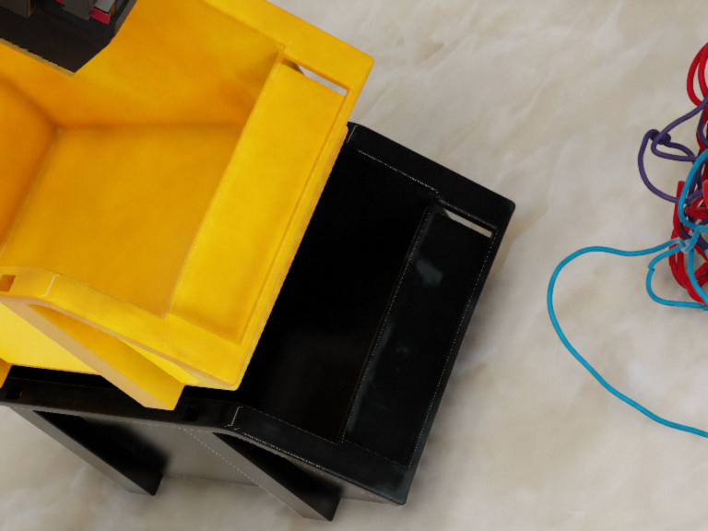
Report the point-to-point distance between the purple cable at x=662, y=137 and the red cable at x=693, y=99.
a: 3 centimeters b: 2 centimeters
b
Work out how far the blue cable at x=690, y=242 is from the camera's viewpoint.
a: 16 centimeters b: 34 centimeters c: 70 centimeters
c
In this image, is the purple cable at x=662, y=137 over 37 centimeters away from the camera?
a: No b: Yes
b
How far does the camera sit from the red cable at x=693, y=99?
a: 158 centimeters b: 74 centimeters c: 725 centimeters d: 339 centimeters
b
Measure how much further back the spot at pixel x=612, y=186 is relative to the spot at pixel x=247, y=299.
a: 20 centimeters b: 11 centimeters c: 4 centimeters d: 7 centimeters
b
